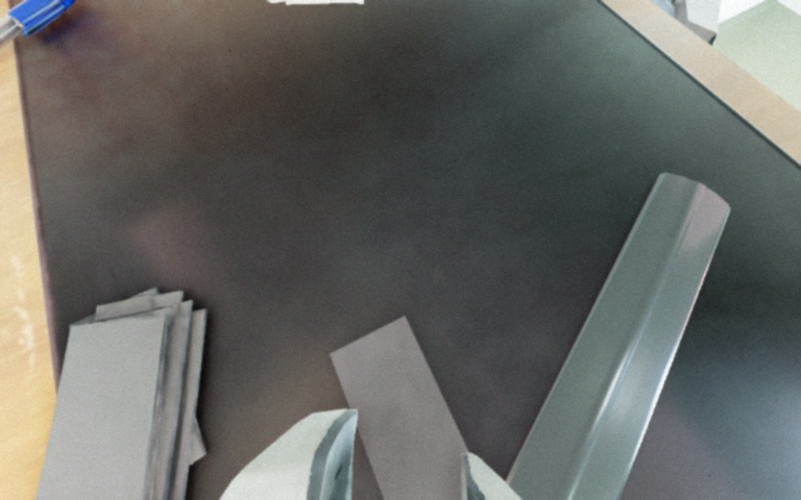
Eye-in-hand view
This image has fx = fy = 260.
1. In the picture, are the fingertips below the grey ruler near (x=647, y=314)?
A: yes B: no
A: yes
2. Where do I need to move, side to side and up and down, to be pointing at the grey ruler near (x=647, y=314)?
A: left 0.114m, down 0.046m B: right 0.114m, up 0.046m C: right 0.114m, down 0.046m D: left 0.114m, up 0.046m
B: right 0.114m, up 0.046m
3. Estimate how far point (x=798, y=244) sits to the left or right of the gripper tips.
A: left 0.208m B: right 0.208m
B: right 0.208m
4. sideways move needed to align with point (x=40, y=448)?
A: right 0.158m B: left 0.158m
B: left 0.158m
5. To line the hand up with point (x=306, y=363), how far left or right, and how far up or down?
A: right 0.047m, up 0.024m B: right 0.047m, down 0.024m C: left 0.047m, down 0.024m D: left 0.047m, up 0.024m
D: left 0.047m, up 0.024m
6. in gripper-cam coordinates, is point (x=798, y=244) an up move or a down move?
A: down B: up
B: up
